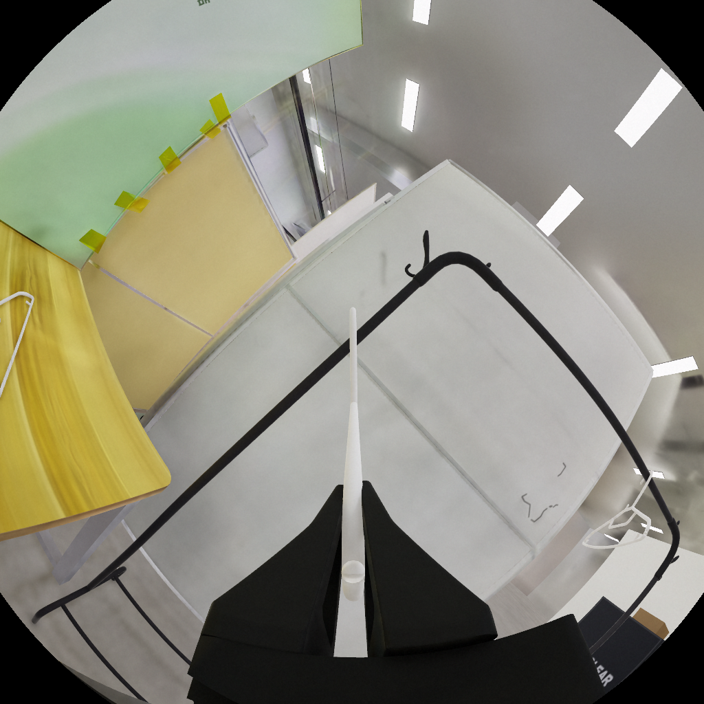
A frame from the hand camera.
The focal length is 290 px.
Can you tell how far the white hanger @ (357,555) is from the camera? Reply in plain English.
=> The white hanger @ (357,555) lies at roughly 7cm from the camera.
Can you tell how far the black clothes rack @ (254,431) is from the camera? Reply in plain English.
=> The black clothes rack @ (254,431) lies at roughly 46cm from the camera.
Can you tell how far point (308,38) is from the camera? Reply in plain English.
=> Point (308,38) lies at roughly 61cm from the camera.
